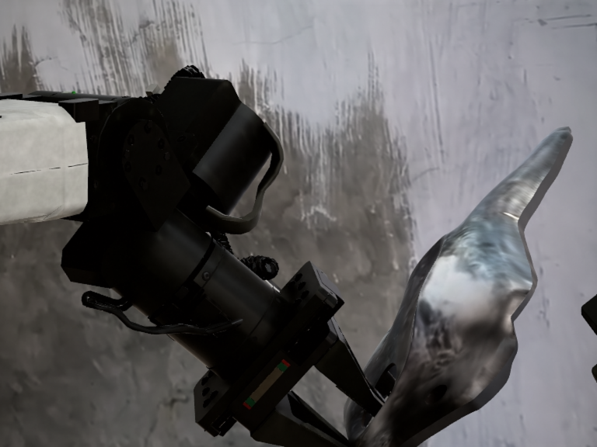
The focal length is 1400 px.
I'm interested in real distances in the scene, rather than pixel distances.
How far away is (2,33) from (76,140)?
1.669ft

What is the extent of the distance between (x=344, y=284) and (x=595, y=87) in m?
0.260

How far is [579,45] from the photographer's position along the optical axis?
3.608 feet

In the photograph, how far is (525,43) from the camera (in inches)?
43.46

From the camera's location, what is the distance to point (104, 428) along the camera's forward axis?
121.5 centimetres

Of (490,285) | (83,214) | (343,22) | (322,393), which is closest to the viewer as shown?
(83,214)

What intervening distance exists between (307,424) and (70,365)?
1.553 ft

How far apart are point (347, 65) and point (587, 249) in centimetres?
24.6

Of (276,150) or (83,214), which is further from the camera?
(276,150)

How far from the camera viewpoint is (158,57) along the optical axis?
1.134 metres

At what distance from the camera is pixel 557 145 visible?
966 mm

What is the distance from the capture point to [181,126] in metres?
0.761

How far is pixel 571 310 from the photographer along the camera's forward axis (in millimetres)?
1151

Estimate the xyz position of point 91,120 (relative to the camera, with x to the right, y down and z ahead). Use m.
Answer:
(-0.100, -0.050, 0.672)

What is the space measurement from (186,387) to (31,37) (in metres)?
0.323

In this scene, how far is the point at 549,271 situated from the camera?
1.145 metres

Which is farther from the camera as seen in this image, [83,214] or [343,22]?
[343,22]

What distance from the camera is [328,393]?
1.190 meters

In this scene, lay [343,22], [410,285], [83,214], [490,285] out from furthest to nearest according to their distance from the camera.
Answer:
[343,22] > [410,285] > [490,285] > [83,214]

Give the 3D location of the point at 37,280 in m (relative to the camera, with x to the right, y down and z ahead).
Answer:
(-0.222, 0.049, 1.189)

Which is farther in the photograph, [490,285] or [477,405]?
[490,285]

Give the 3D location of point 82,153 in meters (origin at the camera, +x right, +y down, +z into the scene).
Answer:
(-0.103, -0.034, 0.668)

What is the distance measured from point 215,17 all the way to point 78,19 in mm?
113
